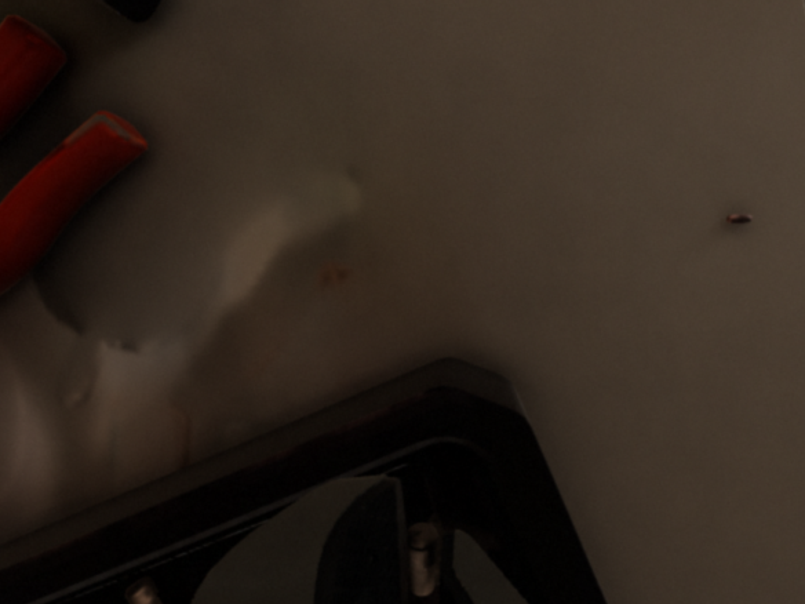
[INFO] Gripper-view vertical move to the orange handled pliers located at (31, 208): up
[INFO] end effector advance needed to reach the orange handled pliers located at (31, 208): 6 cm
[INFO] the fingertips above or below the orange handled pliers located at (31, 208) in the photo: below
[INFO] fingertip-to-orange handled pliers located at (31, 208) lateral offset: left by 13 cm
